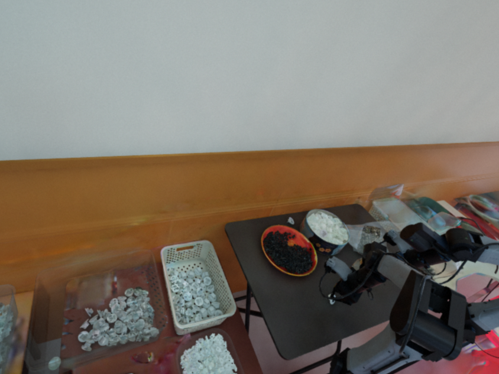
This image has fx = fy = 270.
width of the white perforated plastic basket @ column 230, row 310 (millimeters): 226
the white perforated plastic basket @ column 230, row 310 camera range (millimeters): 967
